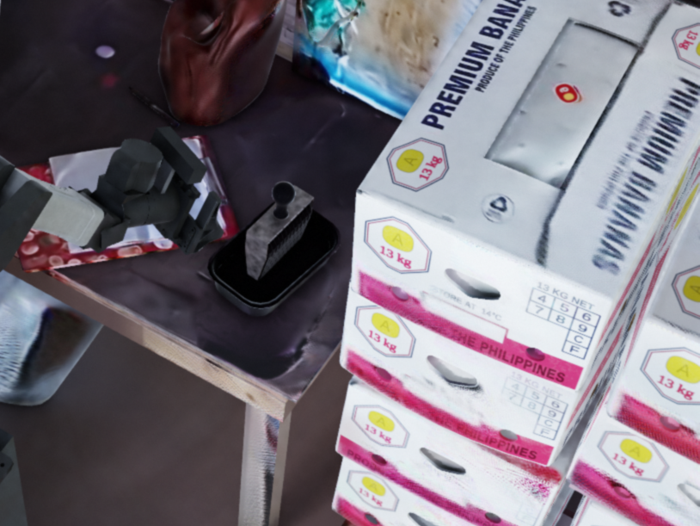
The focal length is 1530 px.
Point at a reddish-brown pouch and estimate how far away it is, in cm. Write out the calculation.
Location: (234, 29)
Edges: (163, 24), (275, 53)
Span in the image = √((275 - 163)² + (53 - 24)²) = 116 px
Physical span ≈ 19.2 cm
Depth = focal length × physical span / span in the image = 1530 × 19.2 / 116 = 253.2 cm
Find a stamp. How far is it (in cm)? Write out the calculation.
Location: (285, 220)
Edges: (249, 275), (300, 189)
Span in the image = √((300 - 249)² + (275 - 189)²) = 100 px
Physical span ≈ 15.3 cm
Depth = focal length × physical span / span in the image = 1530 × 15.3 / 100 = 234.1 cm
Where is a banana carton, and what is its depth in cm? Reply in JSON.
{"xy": [490, 225], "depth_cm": 187.3}
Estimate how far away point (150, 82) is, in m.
2.621
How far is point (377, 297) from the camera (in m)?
2.059
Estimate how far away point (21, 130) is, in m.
2.534
